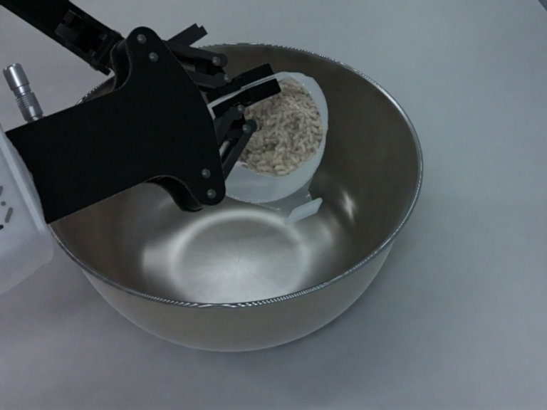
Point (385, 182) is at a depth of sixty centimetres.
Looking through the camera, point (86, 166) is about forty-three centimetres away.
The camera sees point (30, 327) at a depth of sixty centimetres.
